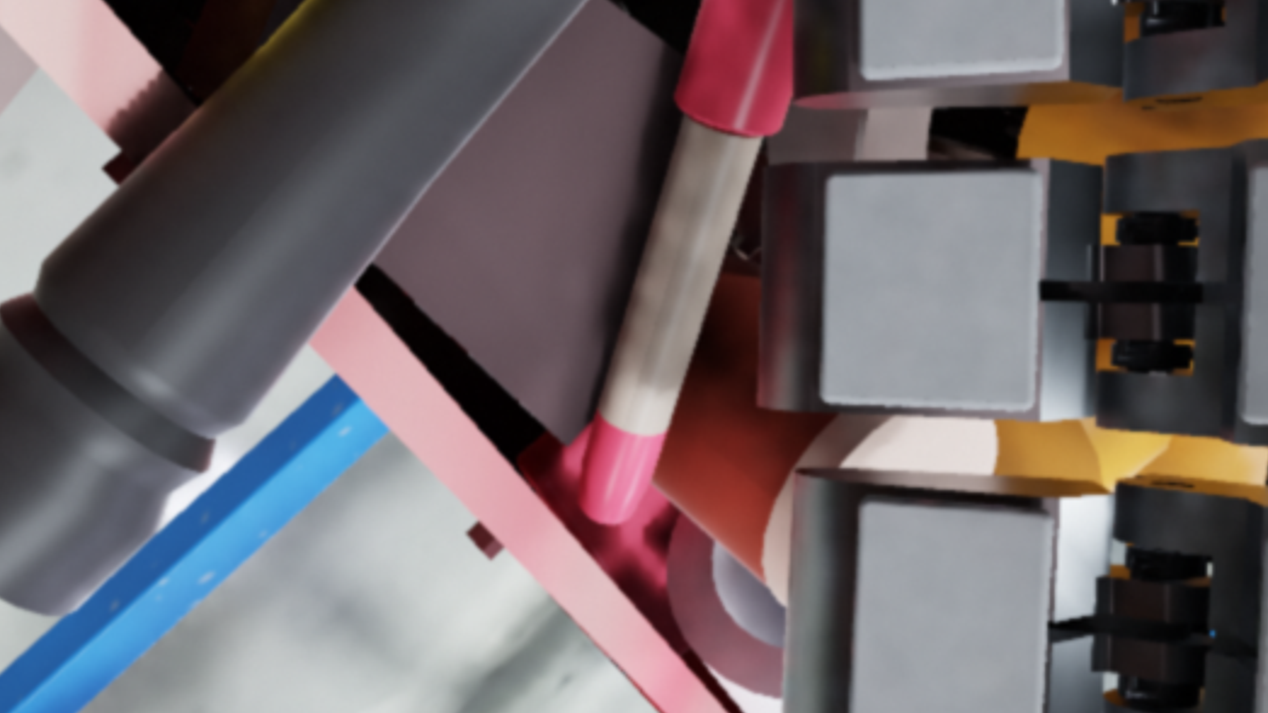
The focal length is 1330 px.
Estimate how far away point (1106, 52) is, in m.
0.144
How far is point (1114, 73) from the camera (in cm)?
14.5
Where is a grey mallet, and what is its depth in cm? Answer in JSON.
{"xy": [224, 219], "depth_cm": 12.0}
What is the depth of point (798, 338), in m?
0.153
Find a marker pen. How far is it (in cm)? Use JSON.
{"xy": [680, 231], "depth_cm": 18.4}
